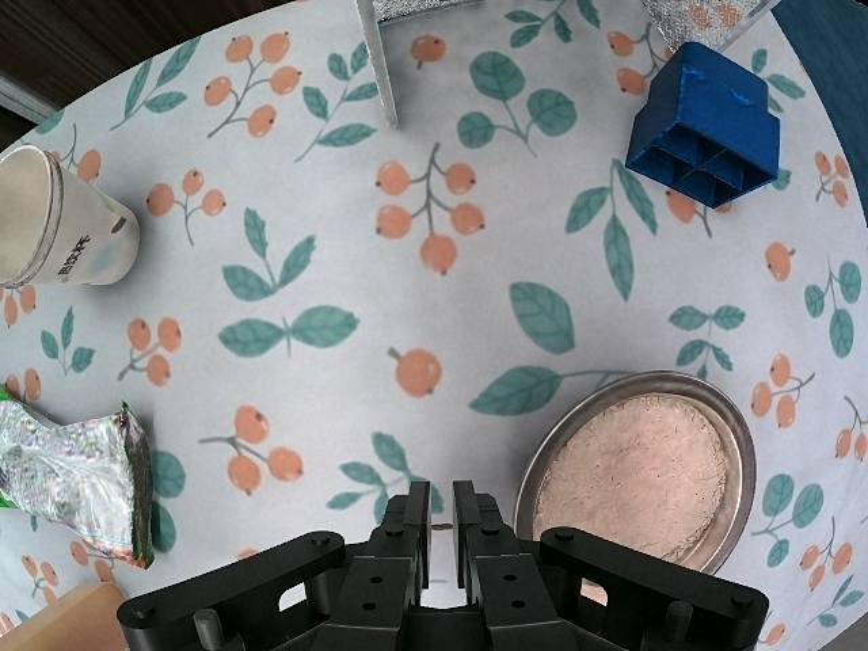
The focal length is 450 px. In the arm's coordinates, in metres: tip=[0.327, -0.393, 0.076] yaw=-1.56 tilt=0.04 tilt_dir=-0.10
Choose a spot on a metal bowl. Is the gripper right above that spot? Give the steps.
Metal bowl: at (613, 392)
Spot straight below the gripper: (440, 452)
Error right in the image ≈ 0.077 m
Error up in the image ≈ 0.034 m
Image right, in the arm's axes = (cos(yaw), sin(yaw)) = (cos(-1.56), sin(-1.56)) = (0.011, -1.000)
Image up, in the arm's axes = (-sin(yaw), cos(yaw)) = (1.000, 0.011)
Move = error right × image right + error up × image up = 0.077 × (0.011, -1.000) + 0.034 × (1.000, 0.011) = (0.035, -0.077) m
Target = tip + move = (0.327, -0.393) + (0.035, -0.077) = (0.362, -0.470) m
Distance to move = √(0.035² + (-0.077)²) = 0.085 m
Lined up (within 0.02 m)? 0.085 ≥ 0.02, so no
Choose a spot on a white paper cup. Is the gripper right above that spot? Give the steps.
White paper cup: at (90, 242)
Spot straight below the gripper: (440, 452)
Error right in the image ≈ -0.177 m
Error up in the image ≈ 0.109 m
Image right, in the arm's axes = (cos(yaw), sin(yaw)) = (cos(-1.56), sin(-1.56)) = (0.011, -1.000)
Image up, in the arm's axes = (-sin(yaw), cos(yaw)) = (1.000, 0.011)
Move = error right × image right + error up × image up = -0.177 × (0.011, -1.000) + 0.109 × (1.000, 0.011) = (0.107, 0.178) m
Target = tip + move = (0.327, -0.393) + (0.107, 0.178) = (0.434, -0.215) m
Distance to move = √(0.107² + 0.178²) = 0.208 m
Lined up (within 0.02 m)? 0.208 ≥ 0.02, so no
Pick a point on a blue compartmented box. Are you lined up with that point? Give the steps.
Blue compartmented box: at (712, 148)
Spot straight below the gripper: (440, 452)
Error right in the image ≈ 0.138 m
Error up in the image ≈ 0.151 m
Image right, in the arm's axes = (cos(yaw), sin(yaw)) = (cos(-1.56), sin(-1.56)) = (0.011, -1.000)
Image up, in the arm's axes = (-sin(yaw), cos(yaw)) = (1.000, 0.011)
Move = error right × image right + error up × image up = 0.138 × (0.011, -1.000) + 0.151 × (1.000, 0.011) = (0.153, -0.136) m
Target = tip + move = (0.327, -0.393) + (0.153, -0.136) = (0.480, -0.529) m
Distance to move = √(0.153² + (-0.136)²) = 0.205 m
Lined up (within 0.02 m)? 0.205 ≥ 0.02, so no
